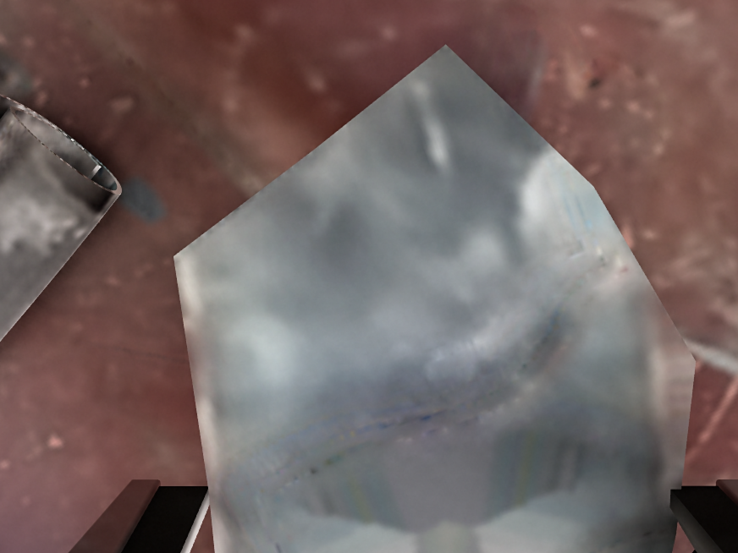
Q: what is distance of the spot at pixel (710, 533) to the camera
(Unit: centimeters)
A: 14.8 cm
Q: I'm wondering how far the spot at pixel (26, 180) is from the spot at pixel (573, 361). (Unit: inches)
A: 3.6 in
